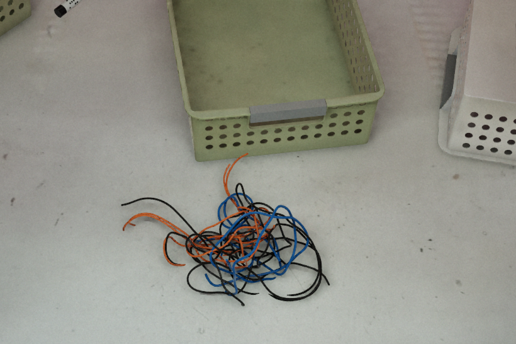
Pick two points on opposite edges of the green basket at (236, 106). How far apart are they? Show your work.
Real span ≈ 21.0 cm
Edges: (179, 81), (376, 60)
Span in the image = sqrt((376 - 179)^2 + (81 - 60)^2) = 198 px
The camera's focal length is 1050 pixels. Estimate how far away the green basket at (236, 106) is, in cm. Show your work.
Depth = focal length * real span / span in the image = 1050 * 21.0 / 198 = 111.4 cm
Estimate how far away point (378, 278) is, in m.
1.037
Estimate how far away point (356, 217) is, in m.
1.085
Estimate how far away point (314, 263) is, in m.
1.050
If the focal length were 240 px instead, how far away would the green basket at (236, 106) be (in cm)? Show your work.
Depth = focal length * real span / span in the image = 240 * 21.0 / 198 = 25.5 cm
